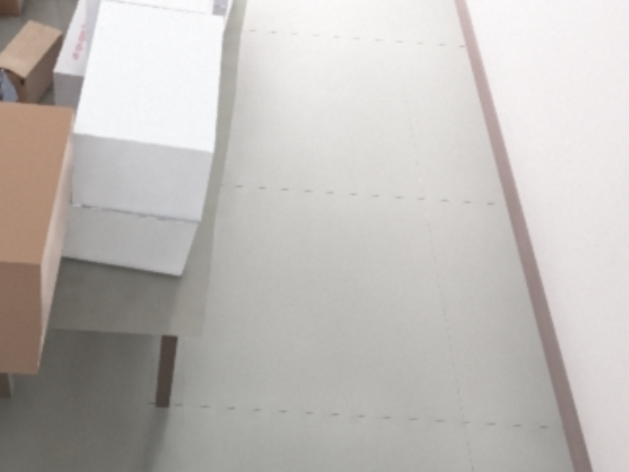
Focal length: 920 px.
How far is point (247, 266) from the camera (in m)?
2.925
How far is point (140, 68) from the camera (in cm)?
210.0
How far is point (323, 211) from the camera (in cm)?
309.7
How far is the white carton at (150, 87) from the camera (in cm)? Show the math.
True size ≈ 50.1 cm
Opposite edges: (134, 212), (161, 7)
Apparent size = sqrt((161 - 134)^2 + (212 - 7)^2) = 207 px
Distance from the camera = focal length * true size / apparent size = 920 * 50.1 / 207 = 222.7 cm
